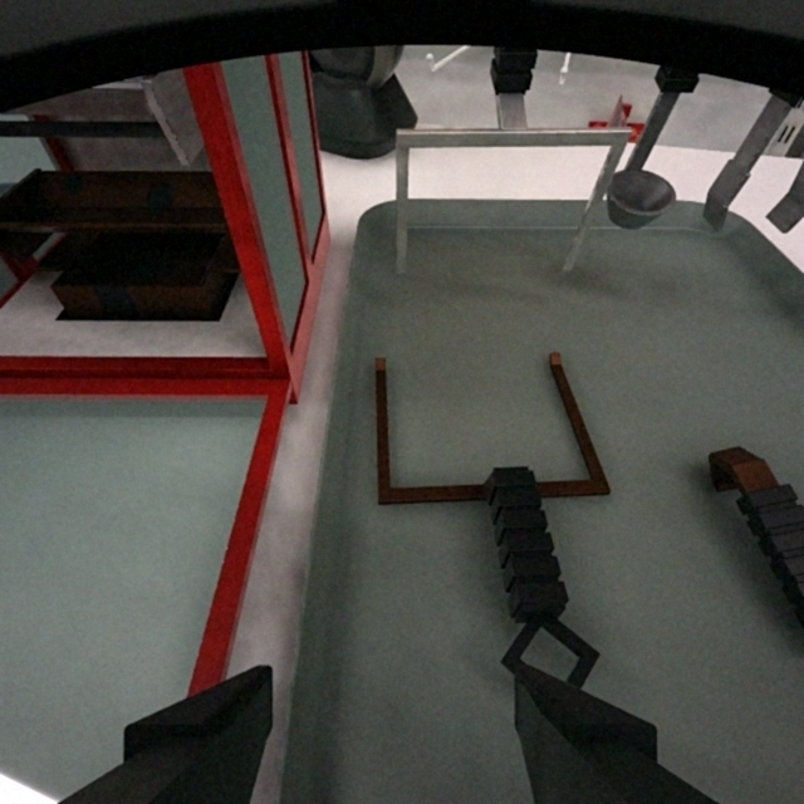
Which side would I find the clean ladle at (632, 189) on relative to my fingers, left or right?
Right

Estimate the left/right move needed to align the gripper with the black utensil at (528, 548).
Right 3.9 cm

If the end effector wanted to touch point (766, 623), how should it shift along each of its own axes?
Right 12.3 cm; down 1.5 cm; forward 6.8 cm

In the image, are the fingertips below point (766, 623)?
Yes

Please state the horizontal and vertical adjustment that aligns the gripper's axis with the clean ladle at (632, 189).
Right 12.0 cm; up 16.8 cm

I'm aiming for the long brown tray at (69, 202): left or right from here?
Left

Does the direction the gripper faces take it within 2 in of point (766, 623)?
No

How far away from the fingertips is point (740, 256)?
33.9 cm

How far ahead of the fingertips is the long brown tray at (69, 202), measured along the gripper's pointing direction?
14.3 cm

